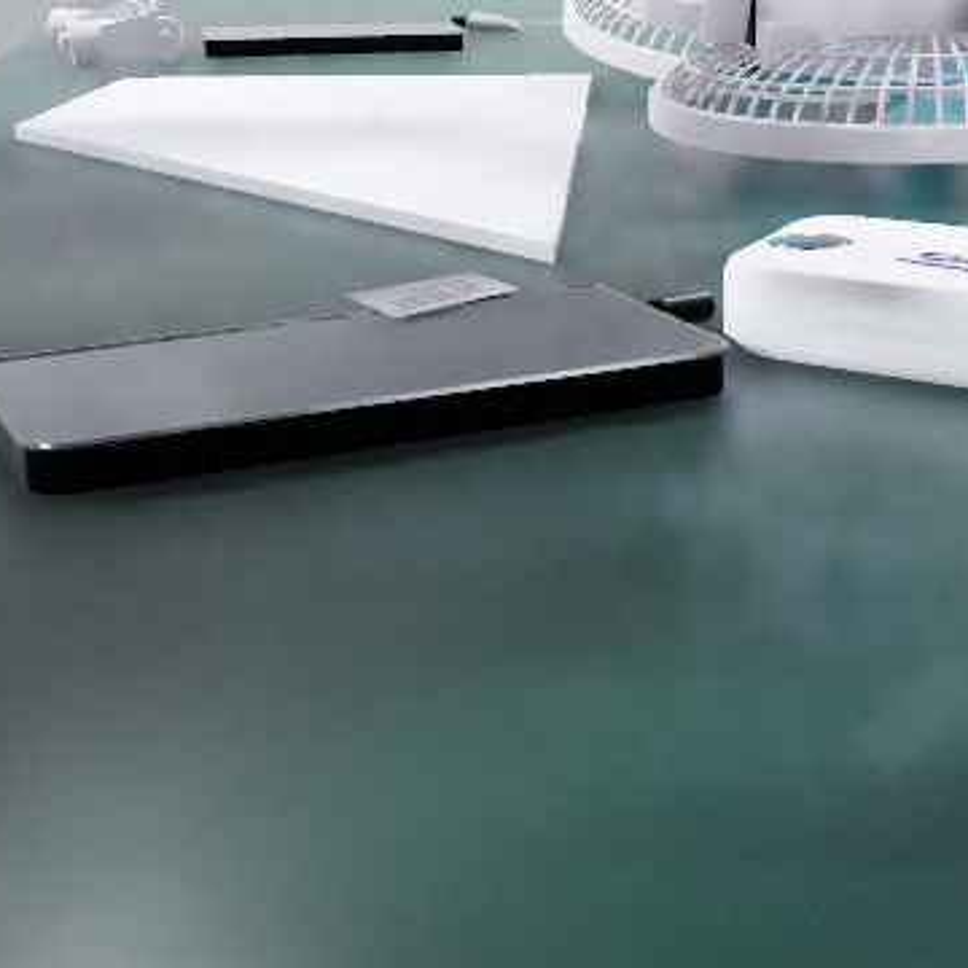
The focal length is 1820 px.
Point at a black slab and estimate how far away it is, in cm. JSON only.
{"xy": [434, 38], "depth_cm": 113.1}
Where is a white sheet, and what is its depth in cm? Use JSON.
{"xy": [380, 162], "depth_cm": 69.0}
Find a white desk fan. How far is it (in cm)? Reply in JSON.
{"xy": [953, 73], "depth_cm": 70.9}
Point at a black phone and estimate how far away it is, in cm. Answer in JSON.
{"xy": [216, 404], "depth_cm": 37.3}
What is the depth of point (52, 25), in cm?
118.0
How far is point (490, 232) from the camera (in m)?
0.561
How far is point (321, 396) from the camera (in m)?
0.377
